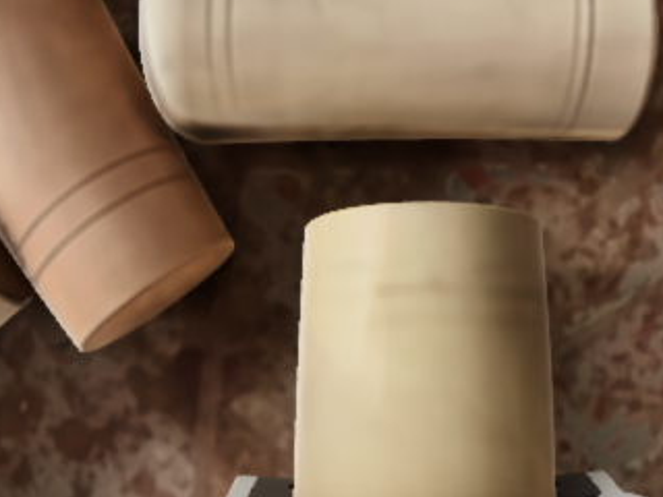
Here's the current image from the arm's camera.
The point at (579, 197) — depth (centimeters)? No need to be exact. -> 20
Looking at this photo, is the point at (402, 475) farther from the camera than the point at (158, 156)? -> no
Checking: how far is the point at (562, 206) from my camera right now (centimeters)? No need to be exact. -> 20
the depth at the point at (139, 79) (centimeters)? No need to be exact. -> 18
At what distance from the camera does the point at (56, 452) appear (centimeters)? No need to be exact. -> 20
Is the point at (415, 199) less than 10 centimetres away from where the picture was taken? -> no
